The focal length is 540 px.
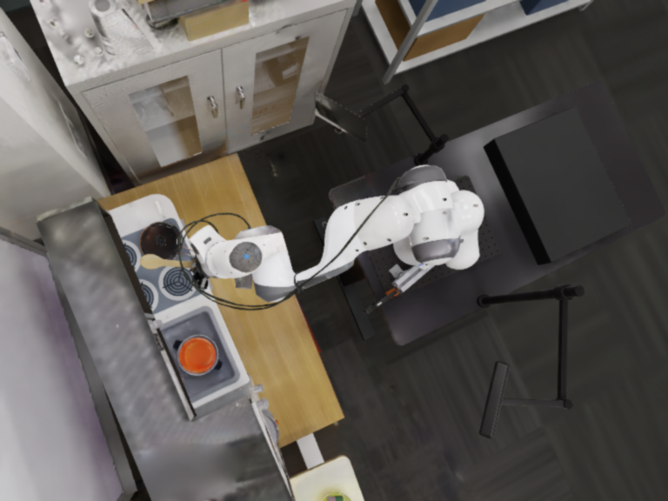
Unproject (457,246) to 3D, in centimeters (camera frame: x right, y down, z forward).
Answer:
(27.0, -0.9, 116.9)

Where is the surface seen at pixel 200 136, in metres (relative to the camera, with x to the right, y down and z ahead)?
(-0.557, -0.477, 2.235)

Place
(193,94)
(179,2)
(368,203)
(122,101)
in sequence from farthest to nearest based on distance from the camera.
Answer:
(193,94)
(122,101)
(179,2)
(368,203)

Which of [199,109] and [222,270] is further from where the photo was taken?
[199,109]

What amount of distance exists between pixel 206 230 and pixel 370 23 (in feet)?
6.21

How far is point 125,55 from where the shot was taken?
1.51m

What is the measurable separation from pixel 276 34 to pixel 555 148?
3.465 feet

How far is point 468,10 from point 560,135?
2.795 feet

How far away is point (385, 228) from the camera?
43.47 inches

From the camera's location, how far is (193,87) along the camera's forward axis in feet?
5.91

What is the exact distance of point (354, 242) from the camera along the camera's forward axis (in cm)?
113.9

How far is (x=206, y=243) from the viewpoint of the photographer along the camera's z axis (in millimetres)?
1273

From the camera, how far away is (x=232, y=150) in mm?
2583

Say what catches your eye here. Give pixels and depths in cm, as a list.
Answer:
- tall white cylinder [123, 34]: 142.5 cm
- white appliance door [259, 408]: 135.5 cm
- orange bowl [190, 353]: 169.7 cm
- wooden spoon [155, 263]: 145.1 cm
- cabinet door [294, 61]: 194.3 cm
- carton [229, 21]: 154.7 cm

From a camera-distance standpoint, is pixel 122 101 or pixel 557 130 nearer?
pixel 122 101

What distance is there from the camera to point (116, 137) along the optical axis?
192.2 cm

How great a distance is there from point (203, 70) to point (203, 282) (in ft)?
2.46

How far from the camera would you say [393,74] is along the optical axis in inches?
106.87
